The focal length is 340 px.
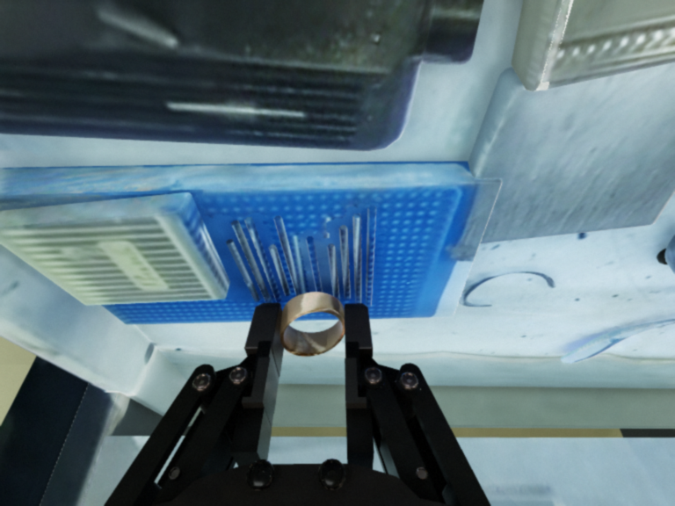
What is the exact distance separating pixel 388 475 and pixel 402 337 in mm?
135

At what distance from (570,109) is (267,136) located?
6.8 centimetres

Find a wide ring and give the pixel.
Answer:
(300,344)

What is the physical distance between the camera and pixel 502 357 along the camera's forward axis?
9.32 inches

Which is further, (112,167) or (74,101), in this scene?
(112,167)

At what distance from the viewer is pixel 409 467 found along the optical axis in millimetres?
80

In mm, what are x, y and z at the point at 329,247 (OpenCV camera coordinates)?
(-3, -2, 108)

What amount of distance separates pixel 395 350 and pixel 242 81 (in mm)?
191

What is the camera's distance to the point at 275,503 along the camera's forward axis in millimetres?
71

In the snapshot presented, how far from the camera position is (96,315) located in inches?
6.11

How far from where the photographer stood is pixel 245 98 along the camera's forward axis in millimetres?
75

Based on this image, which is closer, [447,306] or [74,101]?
[74,101]

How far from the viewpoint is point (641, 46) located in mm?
60

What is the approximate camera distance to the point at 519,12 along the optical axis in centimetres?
6.8

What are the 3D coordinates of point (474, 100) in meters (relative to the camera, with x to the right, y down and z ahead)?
(0.033, -0.037, 0.083)

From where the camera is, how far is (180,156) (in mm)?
96

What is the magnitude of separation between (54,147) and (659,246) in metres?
0.207

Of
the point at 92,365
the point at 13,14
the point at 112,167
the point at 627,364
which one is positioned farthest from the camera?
the point at 627,364
